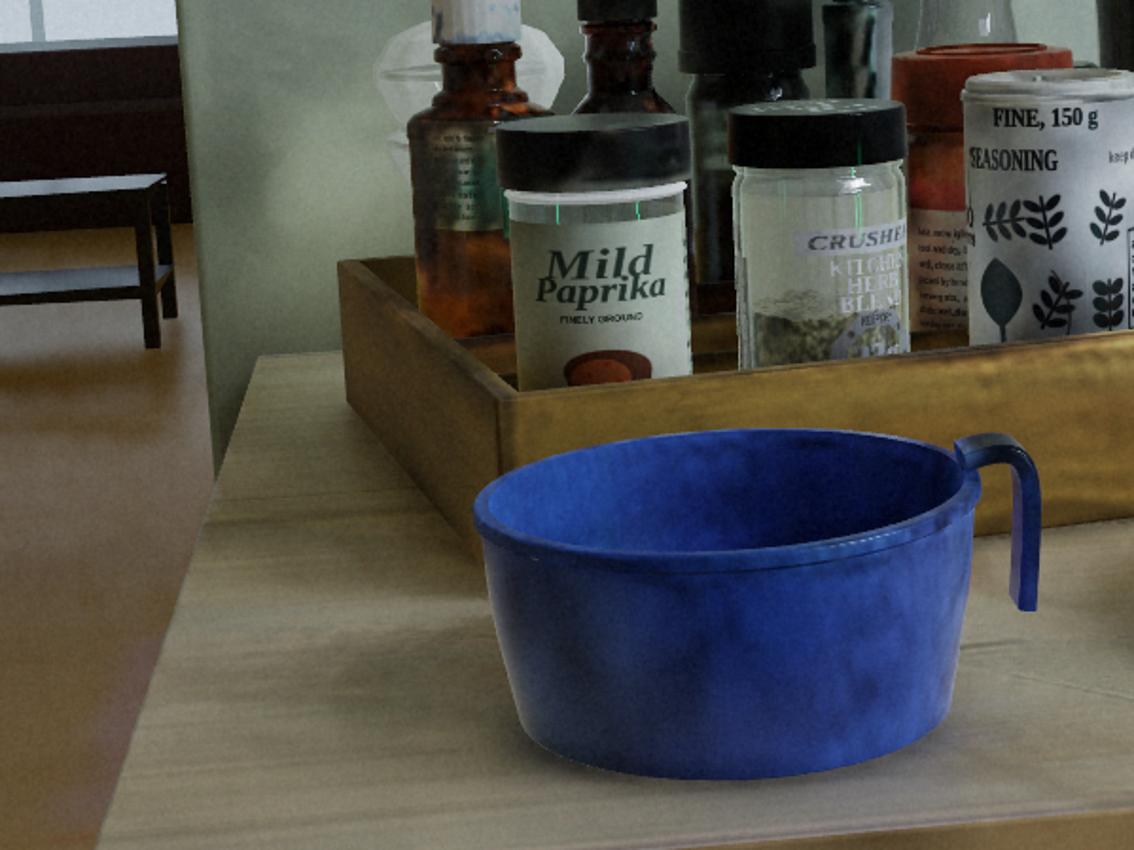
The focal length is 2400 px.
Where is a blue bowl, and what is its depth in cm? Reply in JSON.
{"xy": [786, 532], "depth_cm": 56.2}
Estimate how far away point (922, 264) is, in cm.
72.5
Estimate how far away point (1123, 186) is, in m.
0.653
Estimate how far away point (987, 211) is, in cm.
65.8
